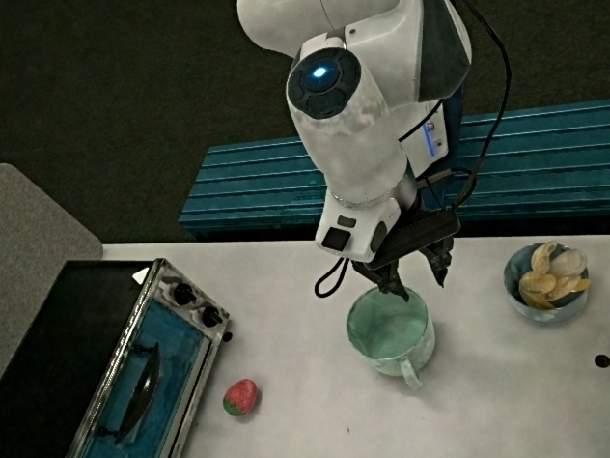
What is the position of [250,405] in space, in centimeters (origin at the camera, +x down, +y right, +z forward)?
(28.2, -8.7, 91.8)

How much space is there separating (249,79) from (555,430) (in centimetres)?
216.1

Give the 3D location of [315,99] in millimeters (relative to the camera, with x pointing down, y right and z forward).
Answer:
(-111, 9, 485)

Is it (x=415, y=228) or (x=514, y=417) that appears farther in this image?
(x=514, y=417)

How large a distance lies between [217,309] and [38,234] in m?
0.44

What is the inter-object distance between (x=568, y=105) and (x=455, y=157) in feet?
0.87

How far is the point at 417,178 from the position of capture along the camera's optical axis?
37.66 inches

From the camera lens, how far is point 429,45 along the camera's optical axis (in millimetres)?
527

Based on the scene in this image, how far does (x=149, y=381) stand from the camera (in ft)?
2.62

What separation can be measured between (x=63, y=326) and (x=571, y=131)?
93.3 cm

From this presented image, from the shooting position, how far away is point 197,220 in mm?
1266

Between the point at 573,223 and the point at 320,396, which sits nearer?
the point at 320,396

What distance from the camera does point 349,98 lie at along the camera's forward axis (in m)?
0.48

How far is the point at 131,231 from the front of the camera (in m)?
2.29

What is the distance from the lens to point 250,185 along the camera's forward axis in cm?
126.1

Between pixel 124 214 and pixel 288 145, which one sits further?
pixel 124 214

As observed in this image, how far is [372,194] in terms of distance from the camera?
21.94 inches

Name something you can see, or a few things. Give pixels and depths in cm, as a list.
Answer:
- black toaster oven (145, 322): 87.3 cm
- strawberry (232, 401): 91.0 cm
- green cup (383, 340): 90.7 cm
